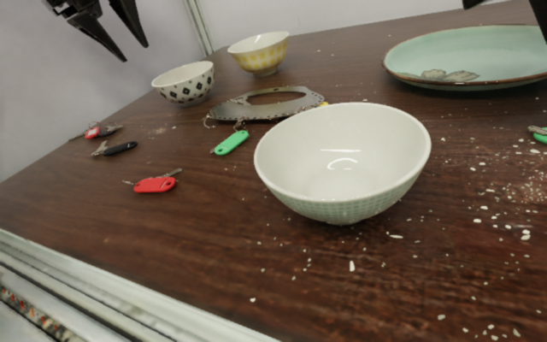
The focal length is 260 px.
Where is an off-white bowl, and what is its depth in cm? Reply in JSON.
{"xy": [330, 149], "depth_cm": 22.3}
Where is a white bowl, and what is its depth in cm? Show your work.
Pixel: (175, 88)
Opposite edges: (159, 94), (214, 76)
Span in the image = √((214 - 159)² + (94 - 76)²) = 58 px
True span ≈ 9.5 cm
Depth = focal length · true span / span in the image = 260 · 9.5 / 58 = 42.6 cm
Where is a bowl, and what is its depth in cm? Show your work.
Pixel: (261, 59)
Opposite edges: (236, 62), (287, 48)
Span in the image = √((287 - 236)² + (62 - 48)²) = 53 px
True span ≈ 9.3 cm
Depth = focal length · true span / span in the image = 260 · 9.3 / 53 = 45.6 cm
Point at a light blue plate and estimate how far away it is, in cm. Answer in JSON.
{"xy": [462, 50], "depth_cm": 36.2}
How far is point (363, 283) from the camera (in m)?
0.15
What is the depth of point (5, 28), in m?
0.45
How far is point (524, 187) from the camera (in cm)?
18.0
